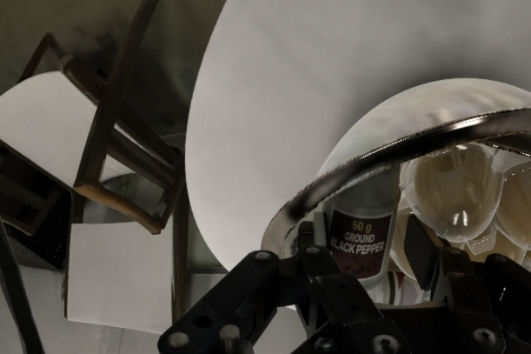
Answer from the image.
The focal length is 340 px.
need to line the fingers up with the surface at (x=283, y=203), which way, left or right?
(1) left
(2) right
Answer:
1
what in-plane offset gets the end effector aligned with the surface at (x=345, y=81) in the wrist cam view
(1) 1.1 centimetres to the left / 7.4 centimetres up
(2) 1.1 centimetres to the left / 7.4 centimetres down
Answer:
1
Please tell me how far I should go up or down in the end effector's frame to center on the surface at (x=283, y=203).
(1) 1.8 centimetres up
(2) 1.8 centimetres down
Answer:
2
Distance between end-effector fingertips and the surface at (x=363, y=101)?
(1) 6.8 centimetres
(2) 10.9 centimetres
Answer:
1
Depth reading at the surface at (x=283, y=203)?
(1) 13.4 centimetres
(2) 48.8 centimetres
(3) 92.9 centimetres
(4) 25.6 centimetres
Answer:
4
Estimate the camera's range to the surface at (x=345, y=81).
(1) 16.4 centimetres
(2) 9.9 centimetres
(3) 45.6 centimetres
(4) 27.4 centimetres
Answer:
1
